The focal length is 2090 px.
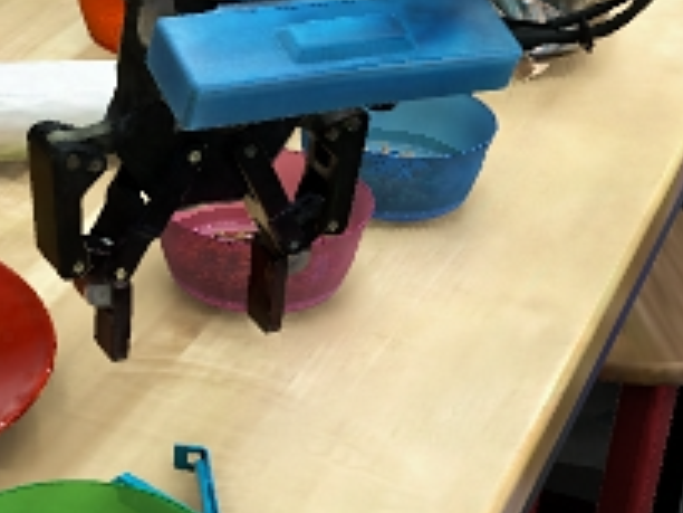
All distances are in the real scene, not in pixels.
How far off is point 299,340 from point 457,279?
11.6cm

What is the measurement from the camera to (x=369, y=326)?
109.3 cm

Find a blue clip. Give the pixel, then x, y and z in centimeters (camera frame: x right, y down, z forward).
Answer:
(199, 471), at (-6.4, 9.6, 94.1)

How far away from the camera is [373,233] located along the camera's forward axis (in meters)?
1.188

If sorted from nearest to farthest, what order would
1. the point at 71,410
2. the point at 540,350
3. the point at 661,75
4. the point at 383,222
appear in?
the point at 71,410, the point at 540,350, the point at 383,222, the point at 661,75

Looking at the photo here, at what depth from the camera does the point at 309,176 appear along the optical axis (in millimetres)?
898

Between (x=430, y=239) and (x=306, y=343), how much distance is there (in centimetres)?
14.4

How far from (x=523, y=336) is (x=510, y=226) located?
0.420 feet

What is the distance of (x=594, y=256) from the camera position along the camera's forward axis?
1.188 meters

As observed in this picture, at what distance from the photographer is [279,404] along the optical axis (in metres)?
1.019

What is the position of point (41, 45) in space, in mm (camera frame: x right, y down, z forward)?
(-196, -138, 1381)

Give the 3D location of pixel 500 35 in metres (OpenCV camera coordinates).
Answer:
(0.059, -0.082, 0.778)

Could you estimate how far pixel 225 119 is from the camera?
73.2cm

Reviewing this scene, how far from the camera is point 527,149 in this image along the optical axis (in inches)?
51.54

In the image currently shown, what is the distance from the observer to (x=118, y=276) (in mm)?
845

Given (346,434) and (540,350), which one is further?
(540,350)

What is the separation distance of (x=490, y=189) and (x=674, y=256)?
26.93 inches
